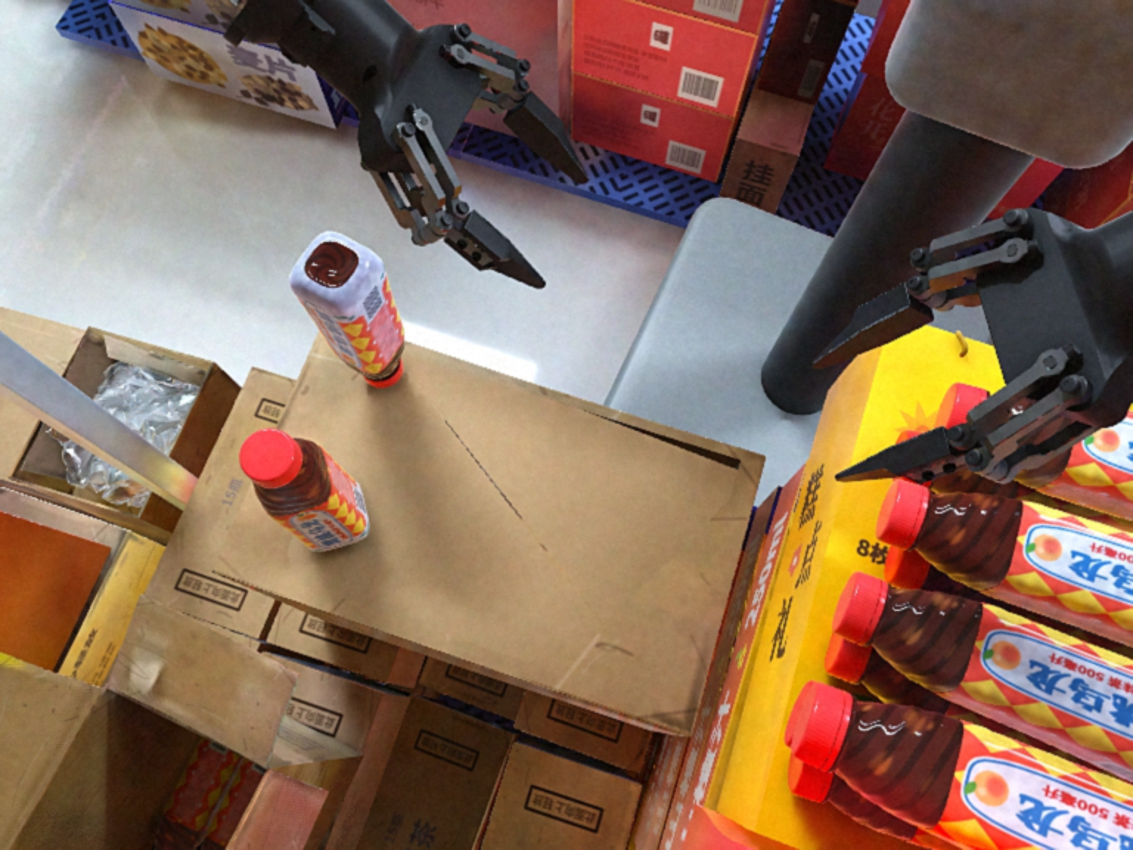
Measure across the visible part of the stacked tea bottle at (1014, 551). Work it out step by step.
True span ~ 6.0 cm
Endpoints: (998, 599), (1032, 503)
Span in pixels = sqrt((1032 - 998)**2 + (599 - 503)**2) = 102 px
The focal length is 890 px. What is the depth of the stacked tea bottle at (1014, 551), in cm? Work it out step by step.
Distance from the camera = focal length * true span / span in pixels = 890 * 6.0 / 102 = 52.4 cm
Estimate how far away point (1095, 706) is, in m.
0.47
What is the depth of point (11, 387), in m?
0.84
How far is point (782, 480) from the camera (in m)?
1.45
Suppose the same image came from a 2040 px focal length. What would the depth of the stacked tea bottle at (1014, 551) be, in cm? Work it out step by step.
Distance from the camera = focal length * true span / span in pixels = 2040 * 6.0 / 102 = 120.0 cm
